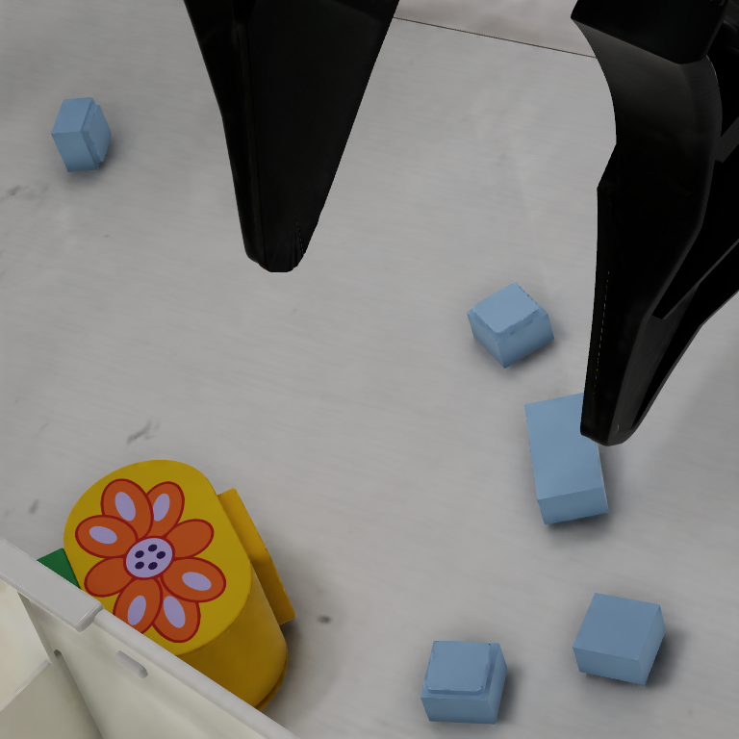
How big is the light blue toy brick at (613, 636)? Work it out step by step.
Actual size ≈ 1.9 cm
Endpoints: (579, 630), (660, 646)
Size in the image = √((660 - 579)² + (646 - 630)²) = 83 px
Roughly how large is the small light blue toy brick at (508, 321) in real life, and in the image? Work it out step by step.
Actual size ≈ 1.8 cm
Endpoints: (492, 294), (528, 354)
Size in the image = √((528 - 492)² + (354 - 294)²) = 70 px
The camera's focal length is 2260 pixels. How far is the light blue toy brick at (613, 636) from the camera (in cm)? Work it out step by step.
Depth = focal length · actual size / size in the image = 2260 · 1.9 / 83 = 51.7 cm
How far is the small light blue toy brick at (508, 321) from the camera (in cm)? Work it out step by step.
Depth = focal length · actual size / size in the image = 2260 · 1.8 / 70 = 58.1 cm
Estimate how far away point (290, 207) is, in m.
0.472
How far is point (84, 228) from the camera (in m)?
0.674
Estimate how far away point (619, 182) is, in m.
0.392
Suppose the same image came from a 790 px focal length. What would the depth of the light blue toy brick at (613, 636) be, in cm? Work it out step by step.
Depth = focal length · actual size / size in the image = 790 · 1.9 / 83 = 18.1 cm
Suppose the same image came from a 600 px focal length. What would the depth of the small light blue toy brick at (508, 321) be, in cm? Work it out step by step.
Depth = focal length · actual size / size in the image = 600 · 1.8 / 70 = 15.4 cm
